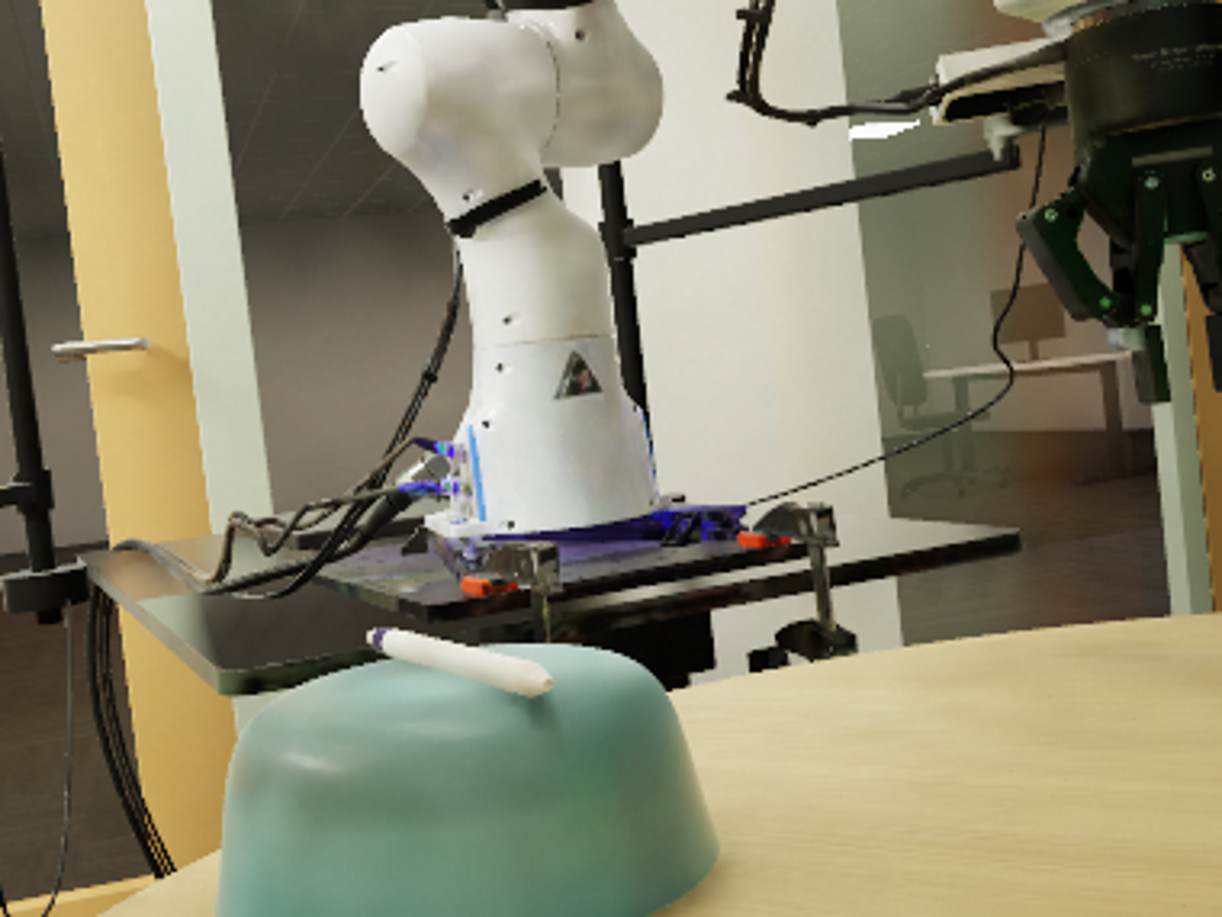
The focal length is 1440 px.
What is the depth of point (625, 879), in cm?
42.7
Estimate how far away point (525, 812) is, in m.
0.417
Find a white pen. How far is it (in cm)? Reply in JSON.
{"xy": [525, 680], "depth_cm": 43.3}
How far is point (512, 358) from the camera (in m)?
1.076
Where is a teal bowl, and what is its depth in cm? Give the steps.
Pixel: (574, 841)
Edges: (222, 839), (697, 778)
Size in pixels = sqrt((697 - 222)^2 + (839 - 778)^2) = 479 px
Actual size ≈ 15.1 cm
Distance = focal length * actual size / size in pixels = 1440 * 15.1 / 479 = 45.4 cm
